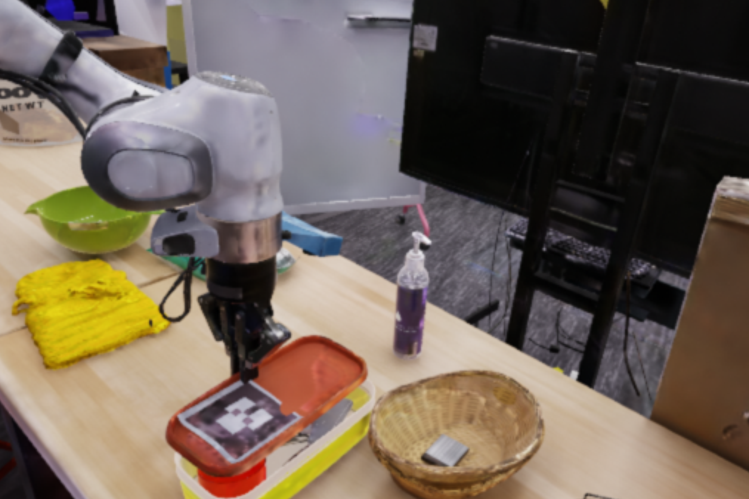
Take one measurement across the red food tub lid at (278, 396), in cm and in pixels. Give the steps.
Actual span ≈ 24.2 cm
Edge pixels: (185, 459), (349, 349)
Apparent span = sqrt((349 - 185)^2 + (459 - 349)^2) = 197 px
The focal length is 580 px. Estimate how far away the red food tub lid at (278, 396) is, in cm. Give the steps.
Distance from the camera = focal length * actual span / apparent span = 580 * 24.2 / 197 = 71.2 cm
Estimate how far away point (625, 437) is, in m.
0.808
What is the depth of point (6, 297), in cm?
96.2
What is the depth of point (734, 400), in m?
0.750
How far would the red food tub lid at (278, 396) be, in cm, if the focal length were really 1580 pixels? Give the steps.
Distance from the camera = focal length * actual span / apparent span = 1580 * 24.2 / 197 = 194.1 cm
